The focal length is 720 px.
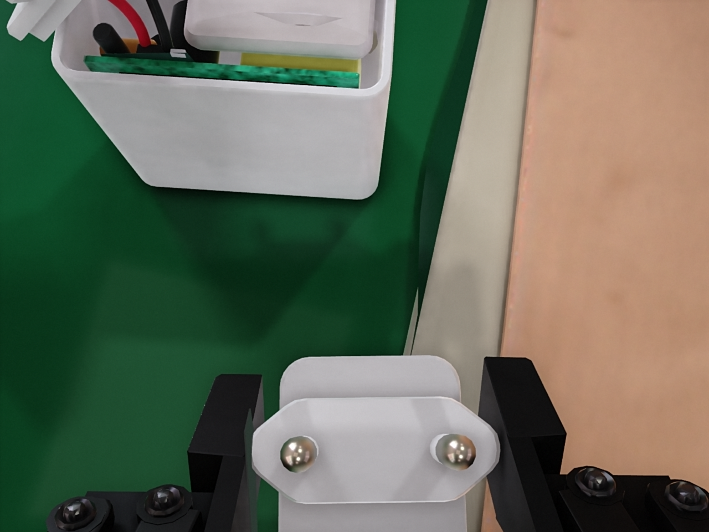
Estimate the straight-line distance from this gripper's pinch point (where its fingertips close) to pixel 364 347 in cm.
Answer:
5.6

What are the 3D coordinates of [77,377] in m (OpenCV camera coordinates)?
(-0.065, 0.026, 0.168)

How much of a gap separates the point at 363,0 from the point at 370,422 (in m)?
0.077

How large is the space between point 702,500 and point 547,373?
0.077 m

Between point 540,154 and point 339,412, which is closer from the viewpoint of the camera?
point 339,412

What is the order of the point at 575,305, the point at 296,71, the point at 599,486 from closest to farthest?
the point at 599,486, the point at 296,71, the point at 575,305

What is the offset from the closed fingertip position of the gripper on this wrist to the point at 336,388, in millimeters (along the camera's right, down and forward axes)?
(-6, -3, 5)

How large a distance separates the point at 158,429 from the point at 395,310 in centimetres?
6.2

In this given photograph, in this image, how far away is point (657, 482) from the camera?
0.087 meters

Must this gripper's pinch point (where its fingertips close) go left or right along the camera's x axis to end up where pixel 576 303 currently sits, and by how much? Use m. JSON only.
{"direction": "right", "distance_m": 0.048}

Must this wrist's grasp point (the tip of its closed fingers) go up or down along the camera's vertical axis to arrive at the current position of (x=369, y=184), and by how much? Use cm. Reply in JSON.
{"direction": "up", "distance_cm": 4.2}

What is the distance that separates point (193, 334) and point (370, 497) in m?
0.086

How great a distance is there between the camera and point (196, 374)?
0.552 ft

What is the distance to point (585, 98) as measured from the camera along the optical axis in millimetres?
176

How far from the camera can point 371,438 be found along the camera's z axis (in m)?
0.098

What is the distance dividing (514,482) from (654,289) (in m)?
0.091

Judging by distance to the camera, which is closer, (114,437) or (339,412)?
(339,412)

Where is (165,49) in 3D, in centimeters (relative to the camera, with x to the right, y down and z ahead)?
(-3.4, -3.9, 12.8)

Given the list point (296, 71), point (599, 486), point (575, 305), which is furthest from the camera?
point (575, 305)

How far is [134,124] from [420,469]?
0.287 ft

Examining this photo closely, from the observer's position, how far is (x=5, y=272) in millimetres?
173

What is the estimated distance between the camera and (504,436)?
0.317 ft

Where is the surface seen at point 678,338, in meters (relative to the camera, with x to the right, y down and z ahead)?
(0.073, 0.016, 0.162)

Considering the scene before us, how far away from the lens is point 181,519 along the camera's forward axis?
86mm

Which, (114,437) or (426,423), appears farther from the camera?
(114,437)

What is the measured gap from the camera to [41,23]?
0.374 ft

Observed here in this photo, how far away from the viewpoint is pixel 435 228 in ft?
0.560
